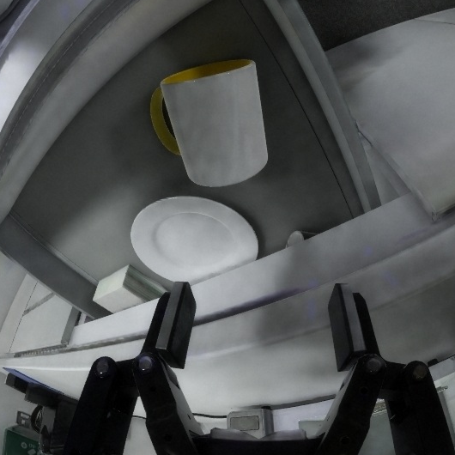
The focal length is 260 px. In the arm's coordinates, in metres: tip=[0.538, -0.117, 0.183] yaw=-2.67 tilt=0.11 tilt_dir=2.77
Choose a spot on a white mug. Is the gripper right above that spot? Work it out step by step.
White mug: pixel (209, 100)
Spot straight below the gripper: (253, 161)
Offset right in the picture ≈ -0.030 m
Offset up in the picture ≈ 0.059 m
Picture right, in the arm's axes = (cos(yaw), sin(yaw)) = (cos(-2.67), sin(-2.67)) = (-0.891, -0.454)
Picture up, in the arm's axes = (-sin(yaw), cos(yaw)) = (0.454, -0.891)
Move = offset right × picture right + offset up × picture up = -0.030 × (-0.891, -0.454) + 0.059 × (0.454, -0.891) = (0.054, -0.039) m
Target = tip + move = (0.538, -0.117) + (0.054, -0.039) = (0.592, -0.156) m
Distance to move = √(0.054² + (-0.039)²) = 0.067 m
Lined up (within 0.02 m)? 0.067 ≥ 0.02, so no
